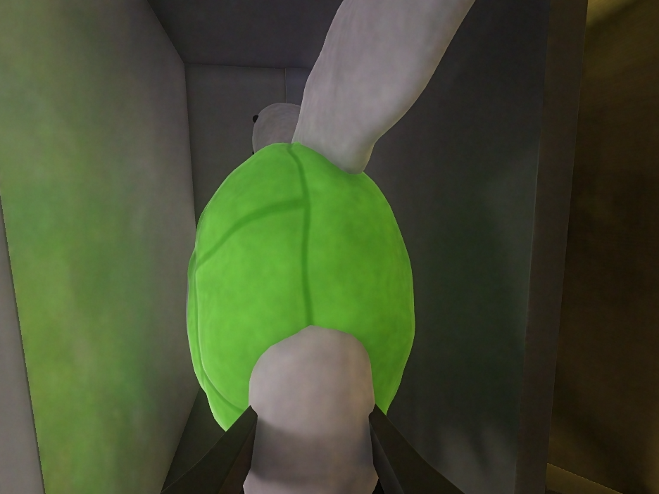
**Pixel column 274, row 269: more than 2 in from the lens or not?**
yes

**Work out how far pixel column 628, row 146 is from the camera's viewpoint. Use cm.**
21.6 cm, roughly.

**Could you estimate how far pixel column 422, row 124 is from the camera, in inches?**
The camera is 8.1 in from pixel column 422, row 124.

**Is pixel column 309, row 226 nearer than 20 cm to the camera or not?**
yes

